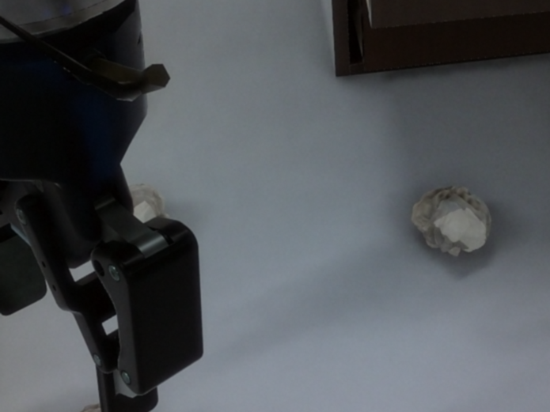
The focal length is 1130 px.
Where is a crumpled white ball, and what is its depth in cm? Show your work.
Pixel: (449, 226)
Edges: (432, 189), (474, 249)
Apparent span = √((474 - 432)² + (249 - 189)²) = 73 px
True span ≈ 3.9 cm
Depth = focal length · true span / apparent span = 1130 · 3.9 / 73 = 60.4 cm
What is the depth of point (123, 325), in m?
0.363
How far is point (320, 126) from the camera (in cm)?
66.3
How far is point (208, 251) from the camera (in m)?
0.593
